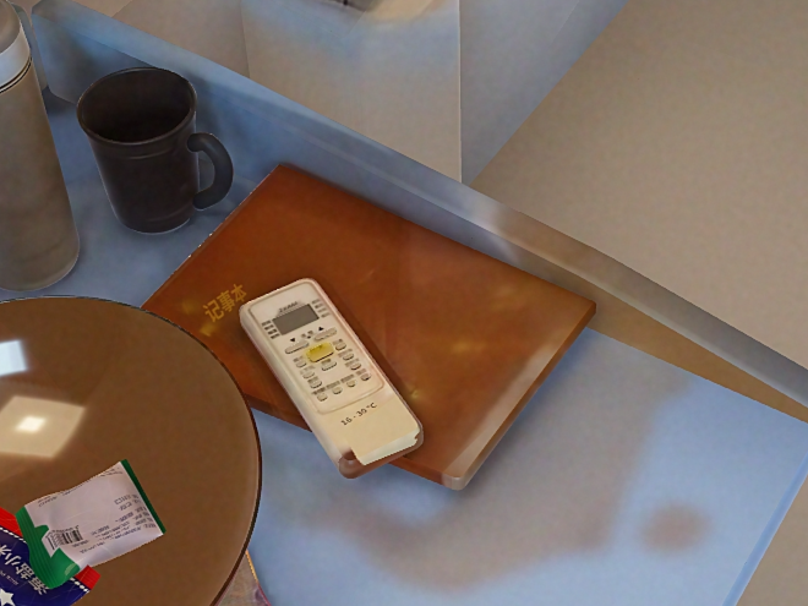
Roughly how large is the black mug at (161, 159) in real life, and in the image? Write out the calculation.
Physical span ≈ 11.5 cm
Opposite edges: (125, 68), (187, 222)
Span in pixels = √((187 - 125)² + (222 - 68)²) = 166 px
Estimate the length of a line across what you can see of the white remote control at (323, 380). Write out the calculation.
Physical span ≈ 5.6 cm
Opposite edges: (292, 401), (367, 351)
Span in pixels = √((367 - 292)² + (401 - 351)²) = 90 px
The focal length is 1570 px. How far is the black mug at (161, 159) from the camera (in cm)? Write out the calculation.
Depth = focal length × physical span / span in pixels = 1570 × 11.5 / 166 = 108.8 cm
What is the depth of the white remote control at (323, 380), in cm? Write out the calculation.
Depth = focal length × physical span / span in pixels = 1570 × 5.6 / 90 = 97.7 cm
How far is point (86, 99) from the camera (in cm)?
106.2
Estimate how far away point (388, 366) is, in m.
0.984
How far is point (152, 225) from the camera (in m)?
1.094
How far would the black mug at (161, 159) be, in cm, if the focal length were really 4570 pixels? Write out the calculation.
Depth = focal length × physical span / span in pixels = 4570 × 11.5 / 166 = 316.6 cm
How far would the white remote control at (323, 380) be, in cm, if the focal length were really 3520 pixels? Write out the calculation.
Depth = focal length × physical span / span in pixels = 3520 × 5.6 / 90 = 219.0 cm
